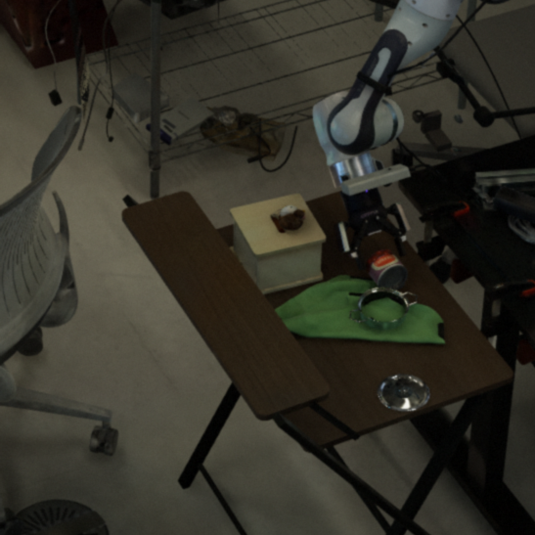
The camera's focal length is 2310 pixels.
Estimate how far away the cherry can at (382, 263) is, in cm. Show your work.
Real span ≈ 6.3 cm
Opposite edges: (369, 274), (394, 255)
Span in the image = √((394 - 369)² + (274 - 255)²) = 31 px
Depth = focal length · real span / span in the image = 2310 · 6.3 / 31 = 469.5 cm
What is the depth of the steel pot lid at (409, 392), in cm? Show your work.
Real span ≈ 9.8 cm
Opposite edges: (377, 392), (429, 392)
Span in the image = 429 - 377 = 52 px
Depth = focal length · real span / span in the image = 2310 · 9.8 / 52 = 435.3 cm
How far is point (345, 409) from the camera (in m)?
4.317
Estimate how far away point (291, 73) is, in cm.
604.4
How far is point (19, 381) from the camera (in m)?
5.340
